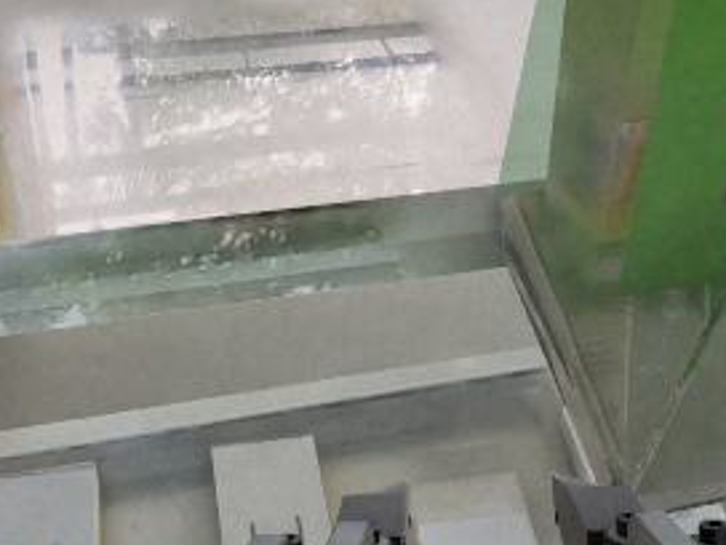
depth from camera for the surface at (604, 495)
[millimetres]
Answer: 189
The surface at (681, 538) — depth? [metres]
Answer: 0.141
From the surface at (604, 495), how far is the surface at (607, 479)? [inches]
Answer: 9.2
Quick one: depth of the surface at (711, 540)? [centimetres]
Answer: 15.5
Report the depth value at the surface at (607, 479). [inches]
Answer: 16.2
